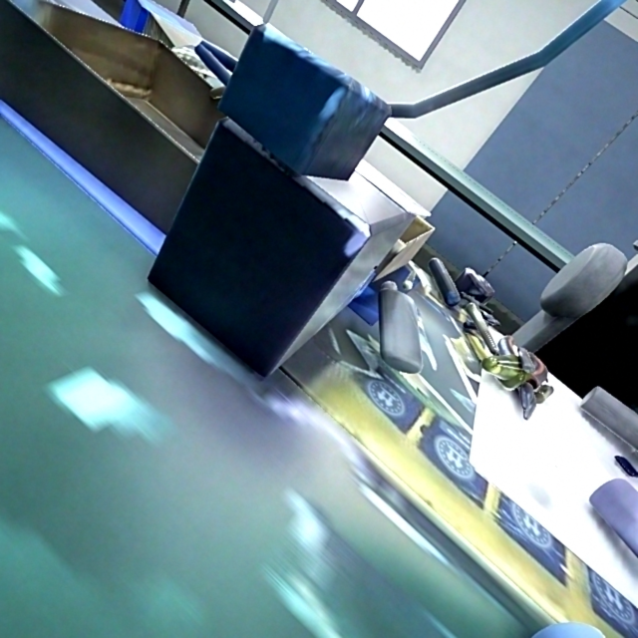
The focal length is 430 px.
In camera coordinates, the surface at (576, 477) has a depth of 36.8 centimetres.
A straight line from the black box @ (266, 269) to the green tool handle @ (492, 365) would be 27.1 centimetres long.
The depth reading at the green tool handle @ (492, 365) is 39.8 centimetres.
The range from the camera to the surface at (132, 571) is 13.8 centimetres.
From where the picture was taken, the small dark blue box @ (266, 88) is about 19.0 centimetres away.
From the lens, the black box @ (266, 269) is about 21.6 centimetres away.
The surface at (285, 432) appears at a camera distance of 22.1 centimetres.
